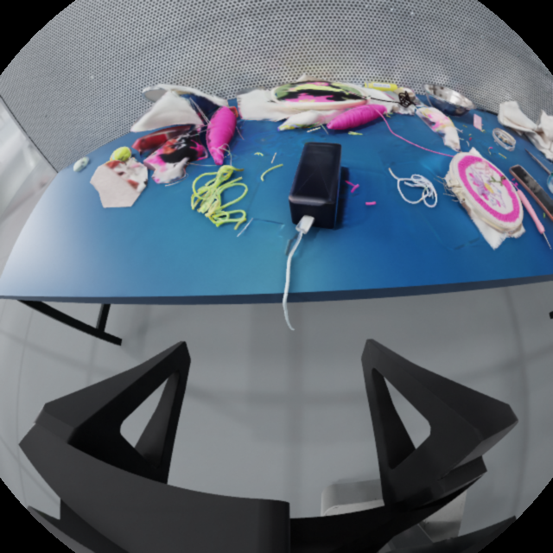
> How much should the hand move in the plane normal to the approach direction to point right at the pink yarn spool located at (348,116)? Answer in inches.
The gripper should go 5.2 inches to the right and 7.8 inches up.
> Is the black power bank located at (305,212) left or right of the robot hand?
Going by the photo, right.
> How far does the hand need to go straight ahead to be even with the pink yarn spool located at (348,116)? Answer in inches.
About 14.7 inches along the axis.
